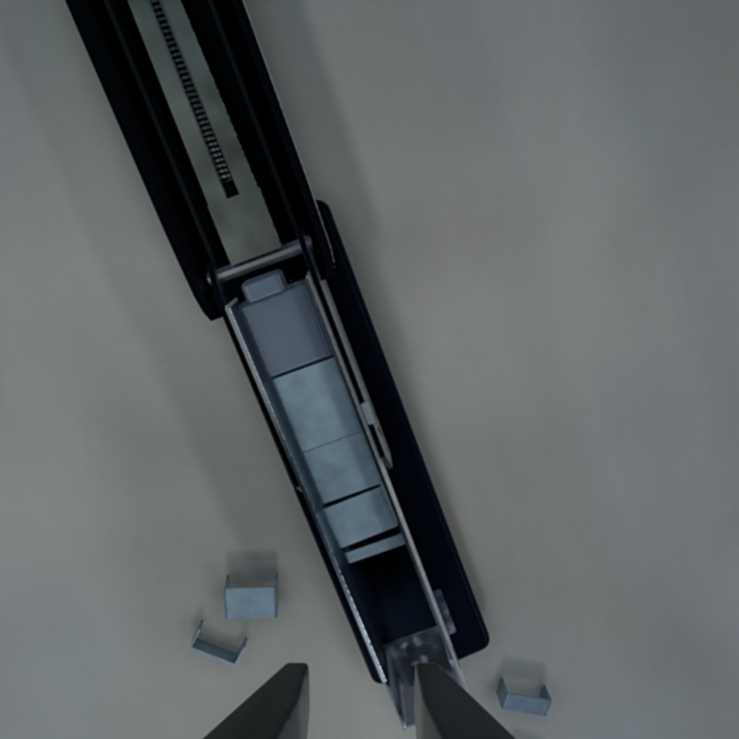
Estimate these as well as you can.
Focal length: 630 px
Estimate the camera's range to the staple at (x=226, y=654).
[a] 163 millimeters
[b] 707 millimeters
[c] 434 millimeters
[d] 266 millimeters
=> [a]
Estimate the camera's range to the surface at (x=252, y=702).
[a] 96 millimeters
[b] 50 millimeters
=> [a]
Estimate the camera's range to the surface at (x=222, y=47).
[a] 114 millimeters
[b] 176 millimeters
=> [a]
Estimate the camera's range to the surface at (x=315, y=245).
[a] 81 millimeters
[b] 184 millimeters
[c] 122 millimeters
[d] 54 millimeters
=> [c]
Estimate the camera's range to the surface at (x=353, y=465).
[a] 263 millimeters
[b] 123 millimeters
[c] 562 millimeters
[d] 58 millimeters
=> [b]
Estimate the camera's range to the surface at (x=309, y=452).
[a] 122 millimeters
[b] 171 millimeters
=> [a]
